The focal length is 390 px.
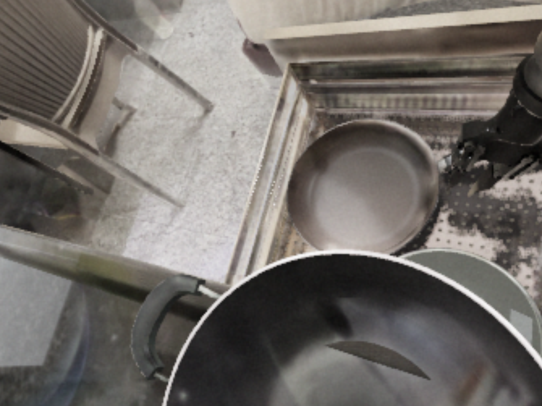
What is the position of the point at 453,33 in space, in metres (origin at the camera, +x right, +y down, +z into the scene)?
(0.229, -0.211, 0.517)

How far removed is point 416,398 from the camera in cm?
24.2

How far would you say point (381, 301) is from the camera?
25.6 cm

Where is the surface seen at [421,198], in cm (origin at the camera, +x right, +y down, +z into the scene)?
(23.3, -0.5, 61.9)

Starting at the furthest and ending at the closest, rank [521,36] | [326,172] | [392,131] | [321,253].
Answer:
[326,172], [392,131], [521,36], [321,253]

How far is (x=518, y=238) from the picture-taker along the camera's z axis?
1.810 feet

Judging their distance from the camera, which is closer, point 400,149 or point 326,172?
point 400,149

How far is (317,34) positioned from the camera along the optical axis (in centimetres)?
58.8

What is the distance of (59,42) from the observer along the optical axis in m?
0.961

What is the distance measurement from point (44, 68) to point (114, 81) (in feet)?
0.796

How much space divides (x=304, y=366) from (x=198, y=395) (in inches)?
3.06

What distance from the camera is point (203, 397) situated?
26.2 cm

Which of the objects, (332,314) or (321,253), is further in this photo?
(332,314)

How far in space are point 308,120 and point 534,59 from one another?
1.327ft

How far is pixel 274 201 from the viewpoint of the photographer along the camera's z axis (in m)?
0.655

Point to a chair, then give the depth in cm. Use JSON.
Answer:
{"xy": [23, 67], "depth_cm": 89.2}

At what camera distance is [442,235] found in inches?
23.33

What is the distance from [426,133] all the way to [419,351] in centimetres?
48.3
